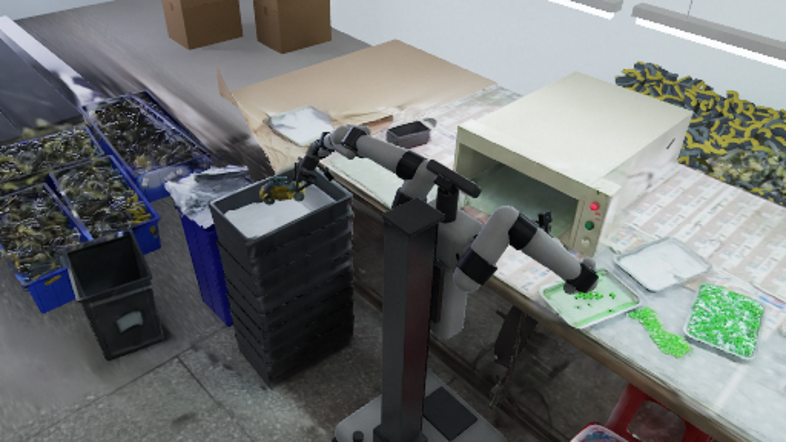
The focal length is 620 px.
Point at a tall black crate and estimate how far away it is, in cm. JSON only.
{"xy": [128, 315], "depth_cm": 267.1}
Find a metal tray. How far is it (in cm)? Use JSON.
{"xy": [574, 316], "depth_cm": 201.6}
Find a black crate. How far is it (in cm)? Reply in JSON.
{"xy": [261, 319], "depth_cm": 237.9}
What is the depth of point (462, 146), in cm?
250.6
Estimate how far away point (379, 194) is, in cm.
256.1
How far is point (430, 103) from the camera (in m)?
3.223
